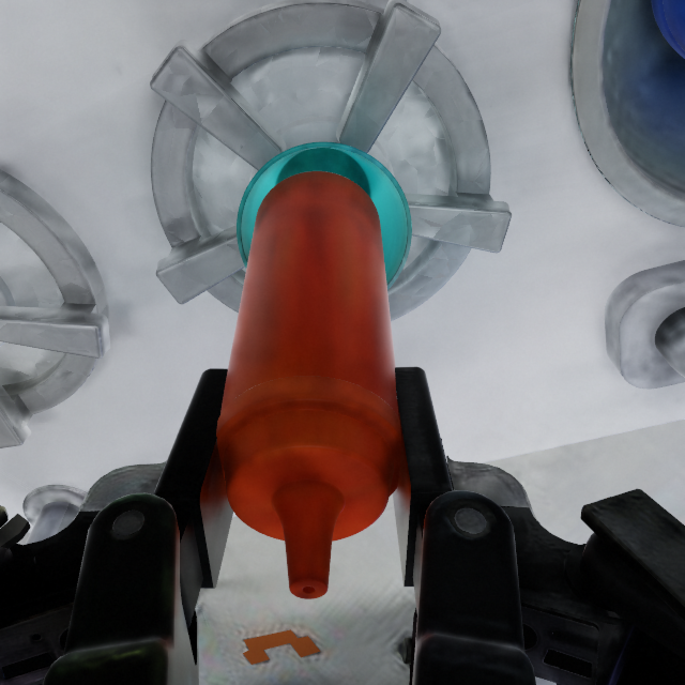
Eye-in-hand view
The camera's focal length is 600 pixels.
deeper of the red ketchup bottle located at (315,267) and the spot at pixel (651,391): the spot at pixel (651,391)
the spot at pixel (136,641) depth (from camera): 6.5 cm
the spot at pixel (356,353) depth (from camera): 10.8 cm
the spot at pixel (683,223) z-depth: 25.4 cm
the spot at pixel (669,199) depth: 24.7 cm
